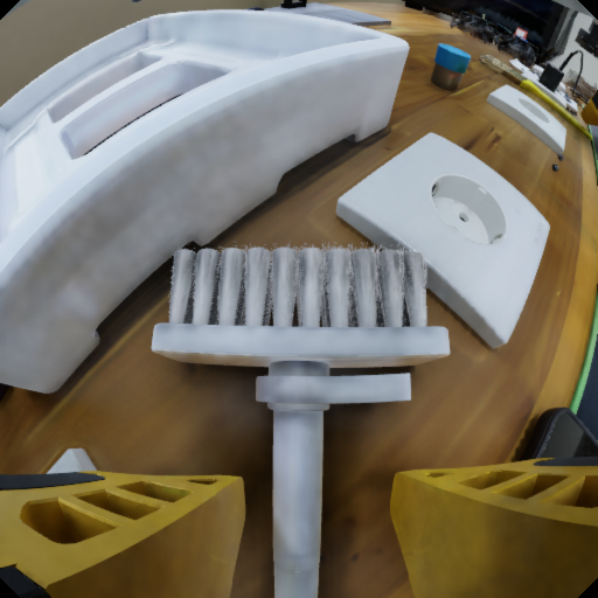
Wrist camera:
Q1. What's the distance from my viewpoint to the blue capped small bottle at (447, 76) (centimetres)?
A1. Approximately 16.0 centimetres.

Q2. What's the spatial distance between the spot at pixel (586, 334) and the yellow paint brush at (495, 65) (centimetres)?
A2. Approximately 37.9 centimetres.

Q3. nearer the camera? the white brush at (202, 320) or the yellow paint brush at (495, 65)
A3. The white brush.

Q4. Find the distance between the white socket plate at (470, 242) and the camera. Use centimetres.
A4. Approximately 9.3 centimetres.

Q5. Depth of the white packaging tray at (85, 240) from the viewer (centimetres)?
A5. Approximately 5.8 centimetres.

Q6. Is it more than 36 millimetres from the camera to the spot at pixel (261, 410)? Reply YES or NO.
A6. YES.

